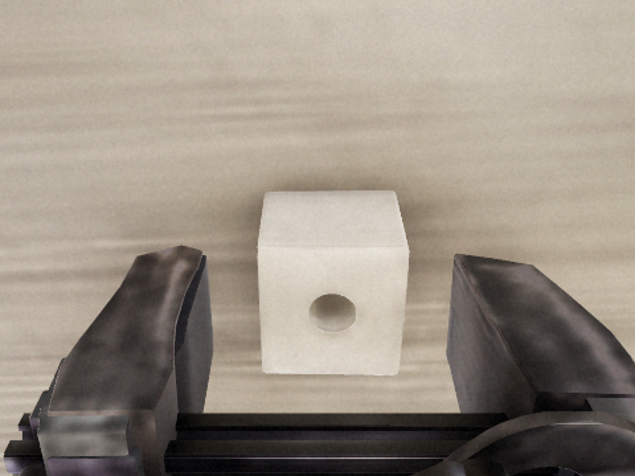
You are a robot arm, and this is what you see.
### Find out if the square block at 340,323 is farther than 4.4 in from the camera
yes

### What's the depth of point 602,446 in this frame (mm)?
~91 mm

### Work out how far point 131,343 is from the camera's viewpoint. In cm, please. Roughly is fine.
~11 cm

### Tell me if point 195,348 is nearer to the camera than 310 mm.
yes

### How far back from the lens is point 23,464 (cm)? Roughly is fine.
~10 cm

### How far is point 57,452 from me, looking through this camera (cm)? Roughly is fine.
~10 cm

